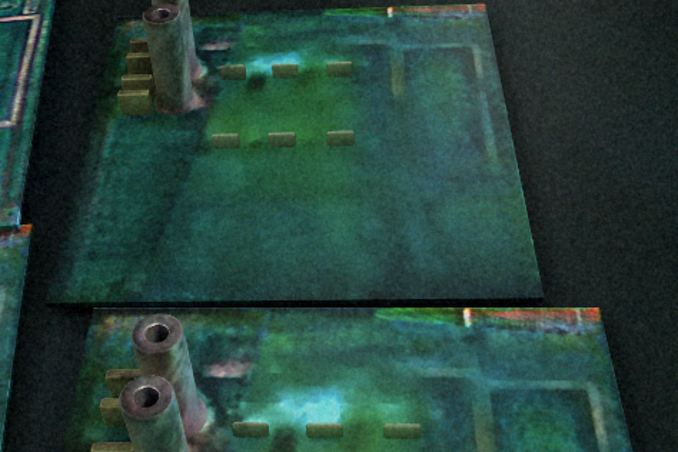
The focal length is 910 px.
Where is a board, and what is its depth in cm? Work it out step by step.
Pixel: (429, 173)
Endpoints: (87, 141), (511, 137)
Size in the image = sqrt((511 - 87)^2 + (141 - 137)^2) = 424 px
Physical size: about 12.2 cm
Depth = focal length * physical size / size in the image = 910 * 12.2 / 424 = 26.2 cm
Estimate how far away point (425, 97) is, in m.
0.27
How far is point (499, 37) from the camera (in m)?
0.29
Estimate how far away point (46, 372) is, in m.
0.22
